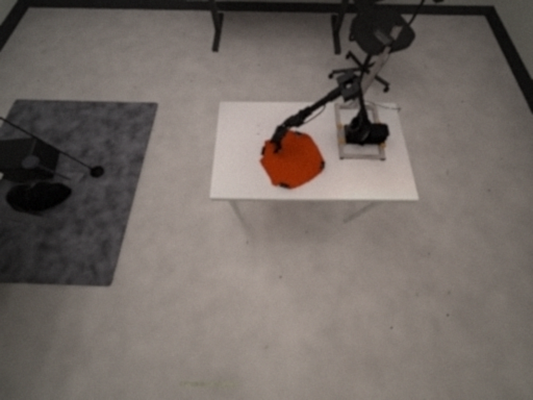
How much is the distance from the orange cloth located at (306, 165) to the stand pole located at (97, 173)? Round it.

1.9 m

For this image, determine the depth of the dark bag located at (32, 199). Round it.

1.5 m

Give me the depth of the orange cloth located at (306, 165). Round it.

1.0 m

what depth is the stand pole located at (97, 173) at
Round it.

1.8 m

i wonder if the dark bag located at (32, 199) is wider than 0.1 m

yep

